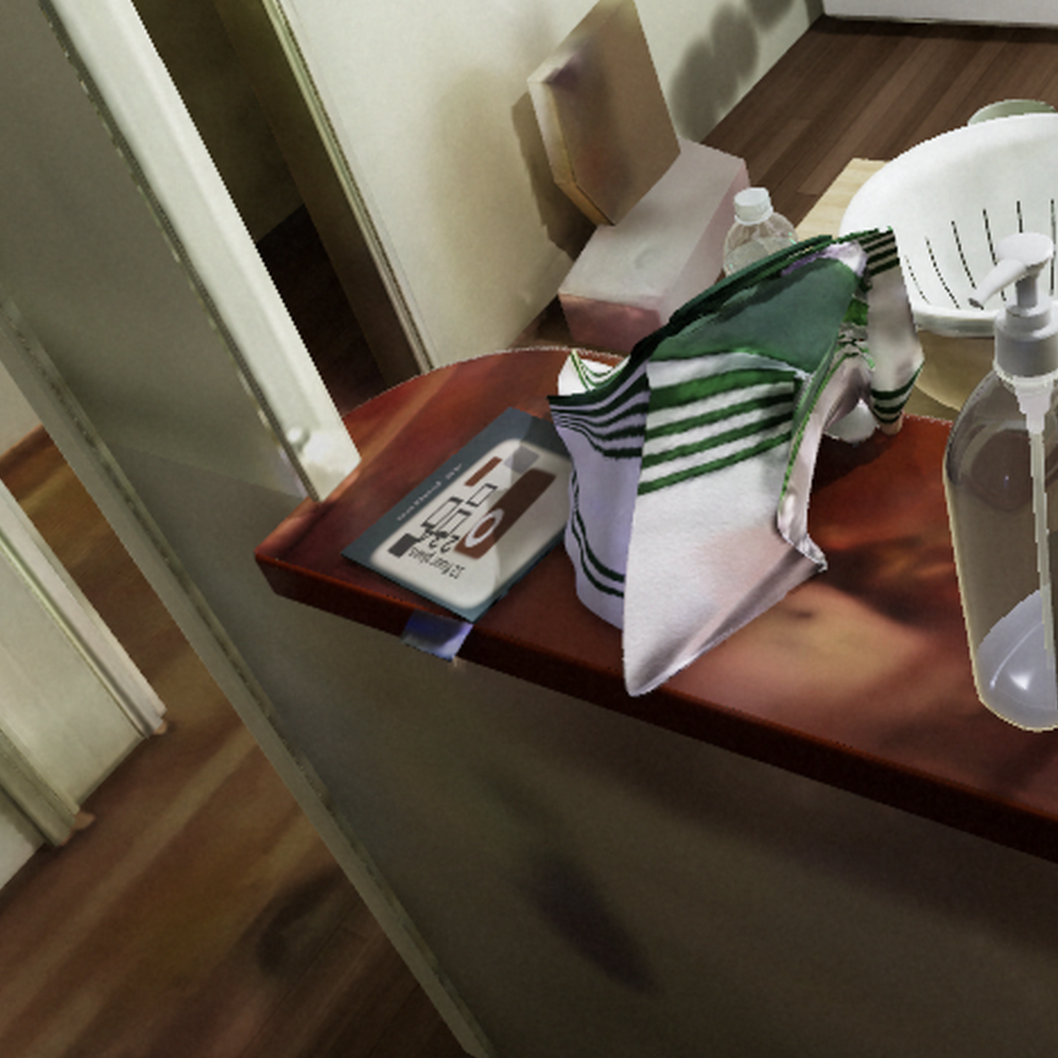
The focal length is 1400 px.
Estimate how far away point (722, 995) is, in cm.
124.3
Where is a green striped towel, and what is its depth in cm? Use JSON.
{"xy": [645, 455], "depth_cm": 75.5}
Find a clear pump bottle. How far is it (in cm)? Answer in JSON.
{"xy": [1050, 503], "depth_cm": 61.2}
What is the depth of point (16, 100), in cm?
83.2
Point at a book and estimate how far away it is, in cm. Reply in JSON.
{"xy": [475, 545], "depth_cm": 91.2}
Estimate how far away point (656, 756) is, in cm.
98.9
